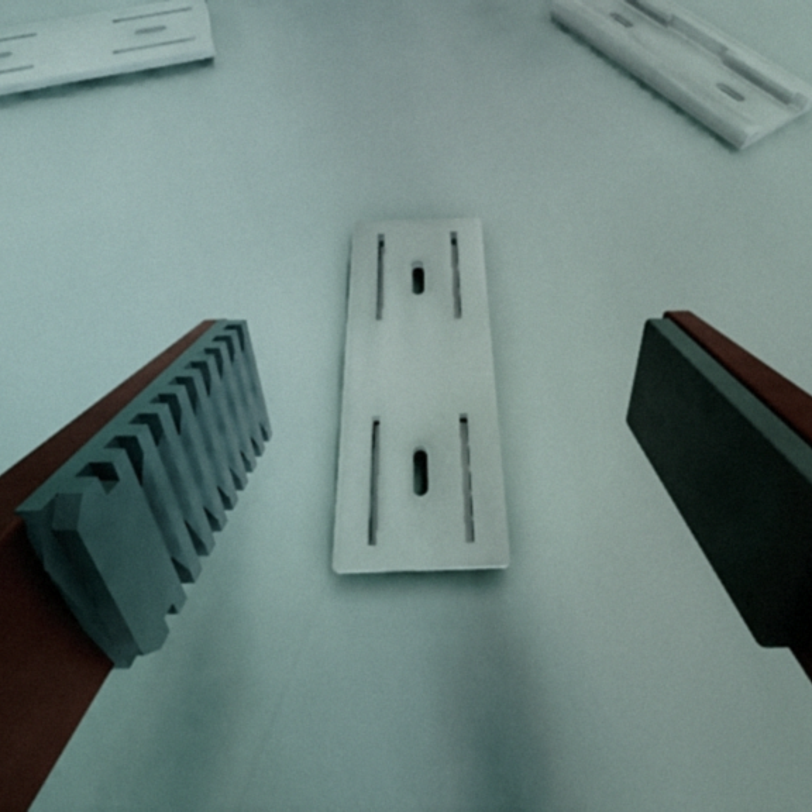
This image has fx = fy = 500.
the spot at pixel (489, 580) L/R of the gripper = right
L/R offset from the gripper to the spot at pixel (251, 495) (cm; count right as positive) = -5.0
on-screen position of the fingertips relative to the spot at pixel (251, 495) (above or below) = above
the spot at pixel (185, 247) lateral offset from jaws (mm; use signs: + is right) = -86
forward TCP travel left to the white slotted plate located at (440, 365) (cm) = 5.4
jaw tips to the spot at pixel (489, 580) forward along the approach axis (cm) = 1.3
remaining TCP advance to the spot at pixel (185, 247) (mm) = 100
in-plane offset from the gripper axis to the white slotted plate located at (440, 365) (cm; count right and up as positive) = -0.1, -2.4
